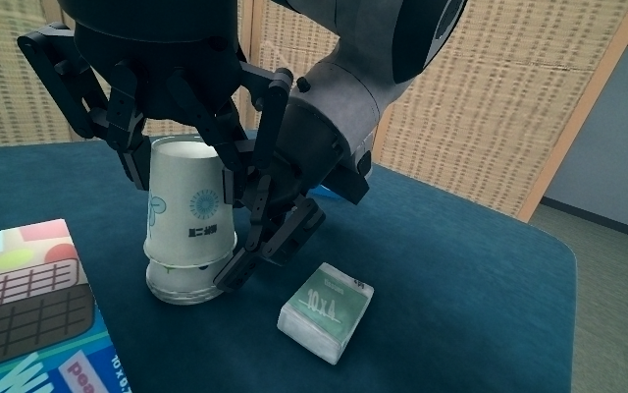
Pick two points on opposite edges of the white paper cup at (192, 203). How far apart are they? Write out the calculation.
Actual size ≈ 10.5 cm
Endpoints: (188, 267), (198, 136)
Apparent size = √((198 - 188)² + (267 - 136)²) = 131 px
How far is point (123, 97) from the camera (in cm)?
15.5
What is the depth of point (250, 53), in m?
0.996
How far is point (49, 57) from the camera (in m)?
0.148
